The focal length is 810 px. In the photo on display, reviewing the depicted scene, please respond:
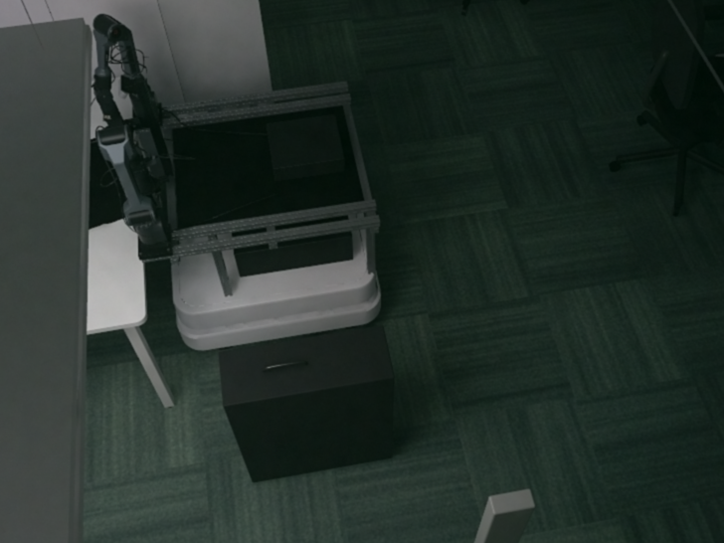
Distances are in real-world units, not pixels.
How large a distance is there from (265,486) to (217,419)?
352mm

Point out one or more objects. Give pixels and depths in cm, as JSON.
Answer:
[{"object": "standing case", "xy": [334, 425], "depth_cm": 281.0}]

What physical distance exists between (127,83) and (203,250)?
59.9 centimetres

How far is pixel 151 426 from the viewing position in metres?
3.264

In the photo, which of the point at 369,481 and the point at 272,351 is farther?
the point at 369,481

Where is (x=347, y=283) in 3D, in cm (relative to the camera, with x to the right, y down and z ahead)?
(-5.7, 4.9, 320.8)

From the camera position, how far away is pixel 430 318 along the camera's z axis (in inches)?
138.44

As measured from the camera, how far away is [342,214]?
113.17 inches

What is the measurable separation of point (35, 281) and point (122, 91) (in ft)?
5.445

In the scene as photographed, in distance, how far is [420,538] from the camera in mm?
2989

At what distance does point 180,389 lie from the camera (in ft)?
11.000

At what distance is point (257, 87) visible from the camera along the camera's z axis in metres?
3.692

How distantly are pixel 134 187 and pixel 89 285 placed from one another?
424 mm

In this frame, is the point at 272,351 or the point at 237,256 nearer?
the point at 272,351

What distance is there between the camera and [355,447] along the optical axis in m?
3.004

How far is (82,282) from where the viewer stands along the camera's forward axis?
112.5 centimetres

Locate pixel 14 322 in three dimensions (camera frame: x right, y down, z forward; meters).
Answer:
(-0.456, 0.067, 1.069)

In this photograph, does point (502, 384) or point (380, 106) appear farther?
point (380, 106)
